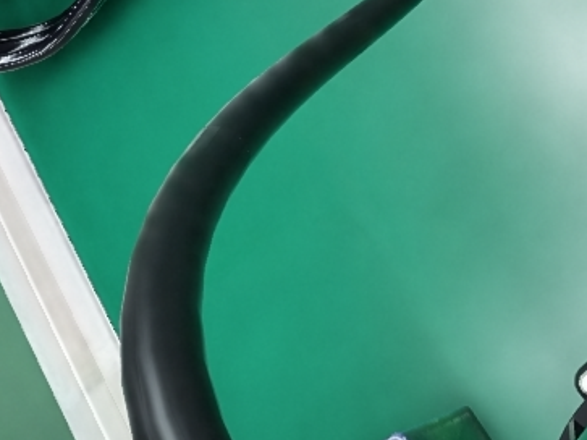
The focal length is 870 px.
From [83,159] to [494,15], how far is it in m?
0.181

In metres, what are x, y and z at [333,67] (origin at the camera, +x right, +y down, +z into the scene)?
(0.006, -0.021, 0.121)

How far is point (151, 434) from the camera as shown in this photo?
0.205ft

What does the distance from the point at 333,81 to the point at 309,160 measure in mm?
31

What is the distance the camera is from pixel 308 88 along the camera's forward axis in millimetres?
113

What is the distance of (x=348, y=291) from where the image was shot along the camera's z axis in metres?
0.322

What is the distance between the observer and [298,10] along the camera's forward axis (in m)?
0.336

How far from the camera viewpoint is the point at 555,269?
28.2cm

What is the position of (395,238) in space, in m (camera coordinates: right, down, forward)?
(0.037, 0.007, 0.313)

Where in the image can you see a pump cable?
[157,377]

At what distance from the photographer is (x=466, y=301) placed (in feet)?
0.978

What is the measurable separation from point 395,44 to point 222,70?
0.073 m

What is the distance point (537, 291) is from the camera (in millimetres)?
285

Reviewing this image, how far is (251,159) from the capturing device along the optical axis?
98mm
